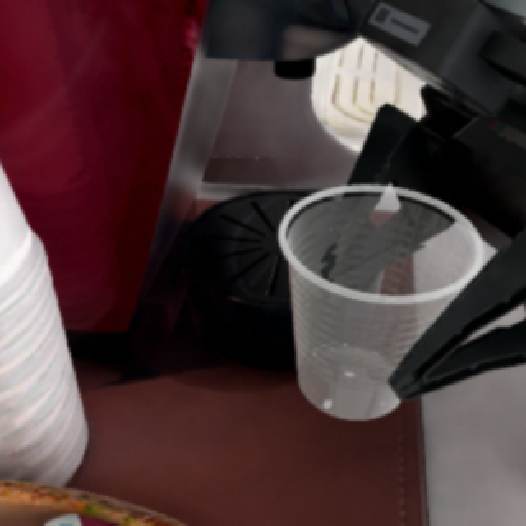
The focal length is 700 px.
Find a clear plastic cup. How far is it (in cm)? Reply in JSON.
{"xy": [344, 337], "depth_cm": 24.1}
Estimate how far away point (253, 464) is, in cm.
30.6
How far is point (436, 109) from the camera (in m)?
0.289
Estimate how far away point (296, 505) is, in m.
0.289
